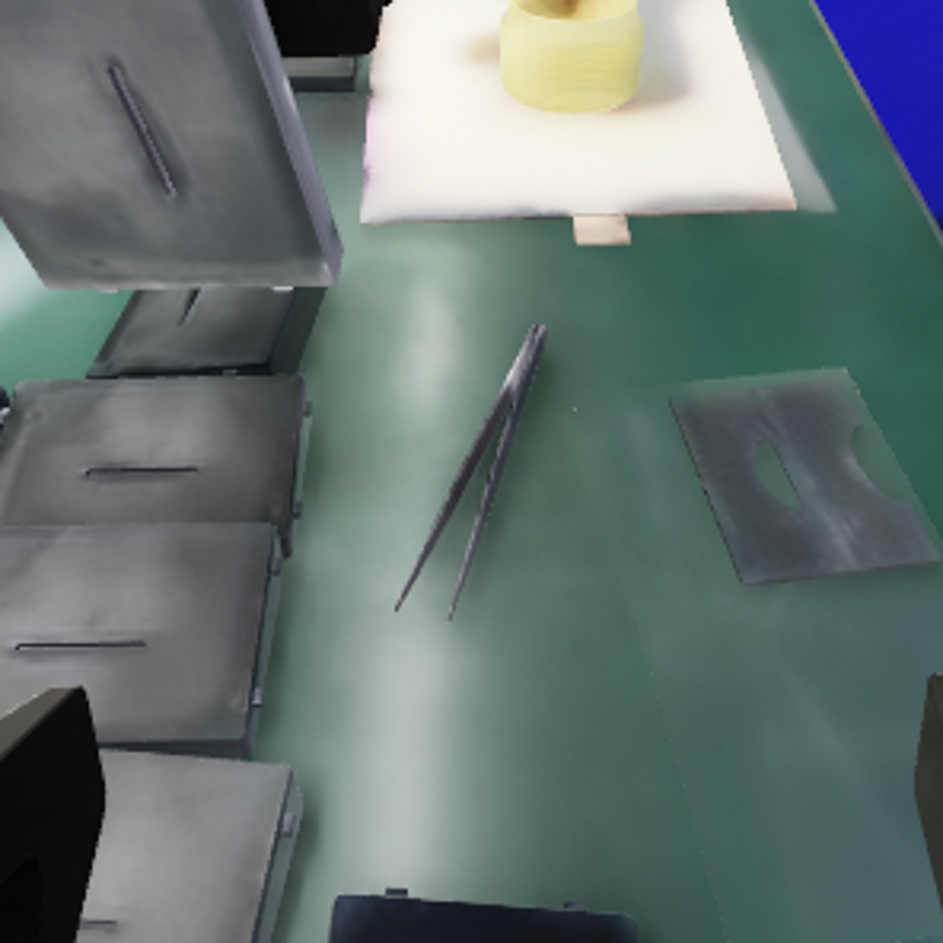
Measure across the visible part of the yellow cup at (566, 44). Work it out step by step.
Actual size ≈ 5.8 cm
Edges: (500, 44), (642, 44)
Apparent size = 642 − 500 = 142 px
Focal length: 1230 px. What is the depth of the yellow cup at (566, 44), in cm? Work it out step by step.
Distance from the camera = focal length × actual size ÷ apparent size = 1230 × 5.8 ÷ 142 = 50.2 cm
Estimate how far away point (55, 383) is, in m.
0.336
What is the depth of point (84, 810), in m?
0.109
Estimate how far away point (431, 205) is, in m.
0.445
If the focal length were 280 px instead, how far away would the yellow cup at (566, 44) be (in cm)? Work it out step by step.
Distance from the camera = focal length × actual size ÷ apparent size = 280 × 5.8 ÷ 142 = 11.4 cm
